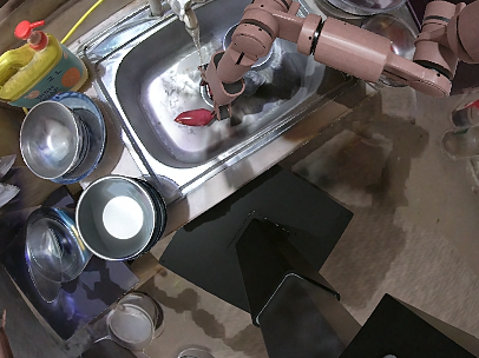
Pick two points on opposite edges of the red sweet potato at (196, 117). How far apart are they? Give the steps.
Physical size ≈ 9.4 cm
Edges: (175, 117), (213, 117)
Apparent size = 213 − 175 = 38 px
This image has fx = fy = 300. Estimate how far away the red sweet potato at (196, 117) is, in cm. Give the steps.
Depth = focal length × physical size / apparent size = 300 × 9.4 / 38 = 74.2 cm
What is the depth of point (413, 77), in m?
0.34
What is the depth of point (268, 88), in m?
0.80
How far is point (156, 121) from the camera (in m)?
0.77
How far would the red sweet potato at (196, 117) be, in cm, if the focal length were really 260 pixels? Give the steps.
Depth = focal length × physical size / apparent size = 260 × 9.4 / 38 = 64.3 cm
